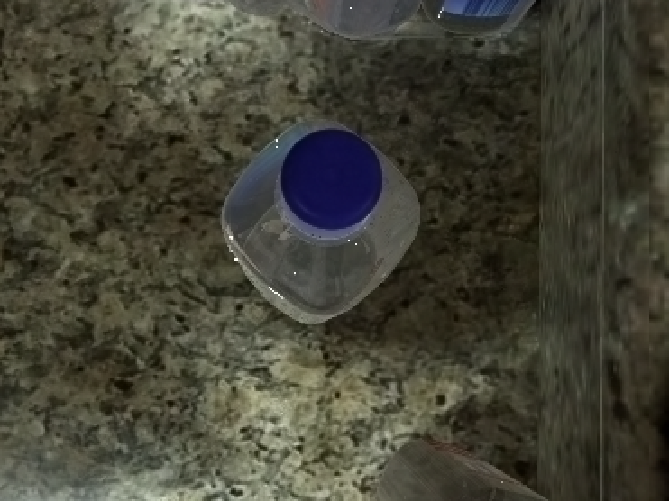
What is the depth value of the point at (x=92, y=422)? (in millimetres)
324 millimetres
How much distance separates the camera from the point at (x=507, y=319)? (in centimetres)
35.2 centimetres
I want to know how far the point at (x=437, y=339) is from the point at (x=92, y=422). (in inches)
7.9 inches
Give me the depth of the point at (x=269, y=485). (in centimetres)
32.7 centimetres
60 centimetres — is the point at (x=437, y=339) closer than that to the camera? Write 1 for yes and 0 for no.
1
